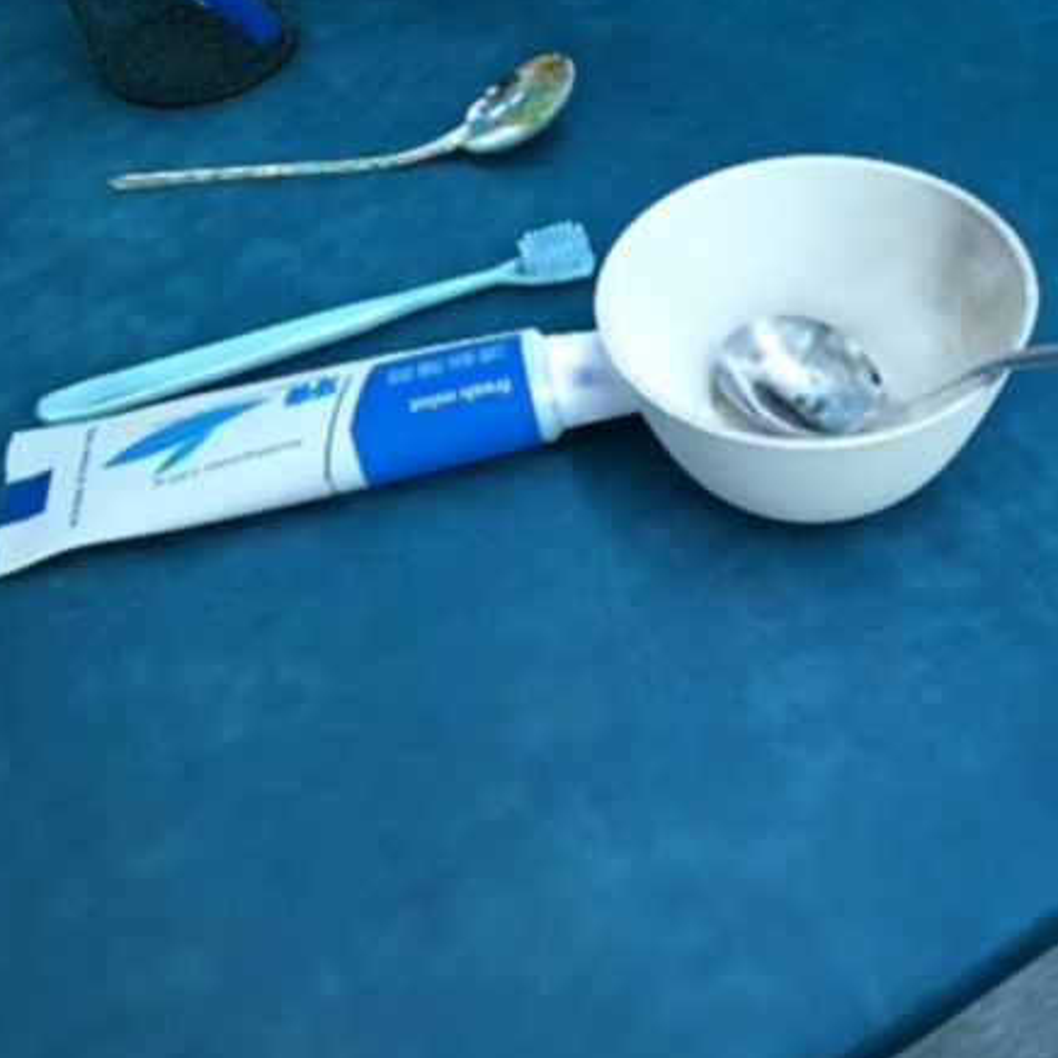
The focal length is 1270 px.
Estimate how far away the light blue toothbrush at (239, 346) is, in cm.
40.6
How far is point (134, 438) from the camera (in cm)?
38.3
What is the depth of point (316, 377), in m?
0.380
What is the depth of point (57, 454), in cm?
38.9
